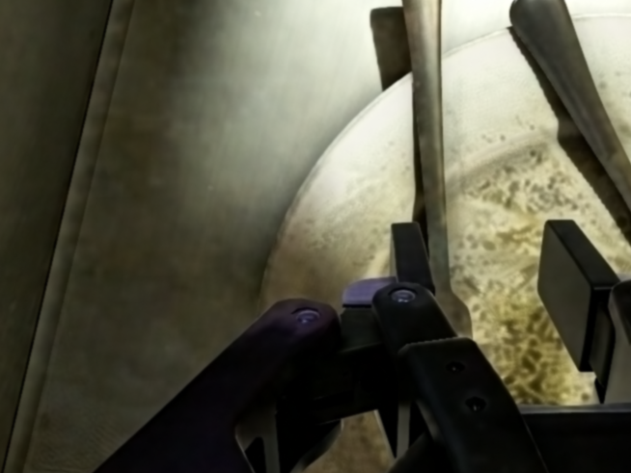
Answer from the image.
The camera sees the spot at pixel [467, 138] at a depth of 26.2 cm.
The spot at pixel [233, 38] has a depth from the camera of 28.4 cm.
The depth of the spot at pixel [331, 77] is 28.4 cm.
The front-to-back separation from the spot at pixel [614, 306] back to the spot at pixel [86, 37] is 15.0 cm.
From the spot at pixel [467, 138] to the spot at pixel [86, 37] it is 15.6 cm.
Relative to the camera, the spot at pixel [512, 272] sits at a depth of 27.5 cm.
